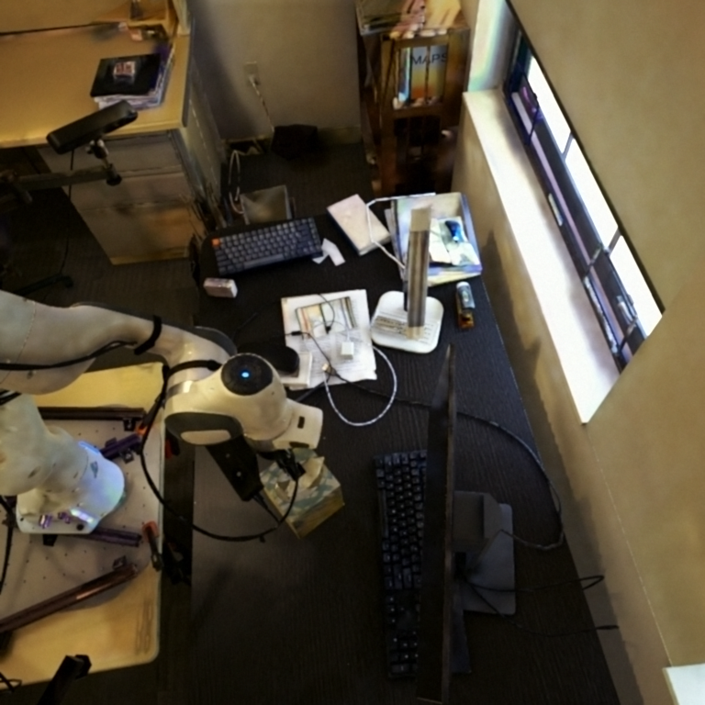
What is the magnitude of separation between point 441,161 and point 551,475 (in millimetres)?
1337

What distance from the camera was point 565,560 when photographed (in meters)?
1.15

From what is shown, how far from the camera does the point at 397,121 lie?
2077 millimetres

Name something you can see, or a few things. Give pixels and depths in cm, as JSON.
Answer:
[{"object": "desk lamp", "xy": [419, 249], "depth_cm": 119.1}, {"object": "blue grey keyboard", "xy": [301, 249], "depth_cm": 161.3}, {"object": "white papers", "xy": [356, 368], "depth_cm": 142.1}, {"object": "black monitor", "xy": [464, 538], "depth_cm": 93.4}]

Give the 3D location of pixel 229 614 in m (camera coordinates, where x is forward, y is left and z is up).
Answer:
(1.132, 0.249, -0.532)

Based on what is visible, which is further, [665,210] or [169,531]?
[169,531]

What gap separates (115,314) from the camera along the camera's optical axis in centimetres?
75.9

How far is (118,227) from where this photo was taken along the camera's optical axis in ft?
7.96

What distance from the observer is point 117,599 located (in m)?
1.14

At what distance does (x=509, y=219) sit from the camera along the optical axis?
1.61m

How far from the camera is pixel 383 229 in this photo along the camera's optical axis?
163.9cm

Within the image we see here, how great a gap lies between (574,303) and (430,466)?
2.109ft

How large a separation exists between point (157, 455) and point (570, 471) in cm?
100.2

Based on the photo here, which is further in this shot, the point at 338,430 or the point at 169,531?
the point at 169,531

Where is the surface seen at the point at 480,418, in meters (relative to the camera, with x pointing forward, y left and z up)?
(1.324, -0.304, -0.156)

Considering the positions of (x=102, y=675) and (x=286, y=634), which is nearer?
(x=286, y=634)

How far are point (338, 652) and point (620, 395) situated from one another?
743mm

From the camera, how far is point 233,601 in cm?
114.5
